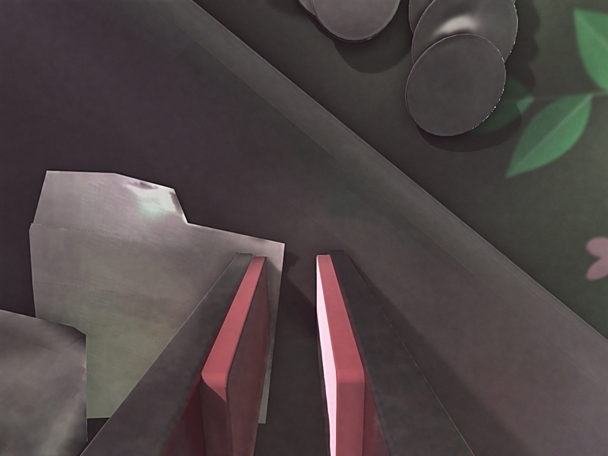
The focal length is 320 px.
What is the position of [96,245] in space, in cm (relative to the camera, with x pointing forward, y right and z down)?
(7.3, -4.8, 0.4)

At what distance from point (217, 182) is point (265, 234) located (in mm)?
16

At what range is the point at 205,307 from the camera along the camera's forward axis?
1.87 inches

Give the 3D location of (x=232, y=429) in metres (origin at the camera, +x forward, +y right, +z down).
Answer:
(0.036, -0.008, 0.023)

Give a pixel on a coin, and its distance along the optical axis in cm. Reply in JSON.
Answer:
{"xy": [434, 92], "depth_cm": 8.5}

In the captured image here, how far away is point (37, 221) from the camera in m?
0.072

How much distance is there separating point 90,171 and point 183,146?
0.021 meters

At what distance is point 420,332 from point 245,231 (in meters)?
0.050

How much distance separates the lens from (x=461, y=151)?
0.094 metres

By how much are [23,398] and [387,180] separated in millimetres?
83

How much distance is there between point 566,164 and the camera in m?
0.093

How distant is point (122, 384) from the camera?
8.3cm

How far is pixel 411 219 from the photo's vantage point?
0.082 metres

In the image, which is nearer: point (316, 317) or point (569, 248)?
point (316, 317)

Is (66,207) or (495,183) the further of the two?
(495,183)

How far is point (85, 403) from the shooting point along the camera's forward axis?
48mm

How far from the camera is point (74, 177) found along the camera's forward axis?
6.8cm
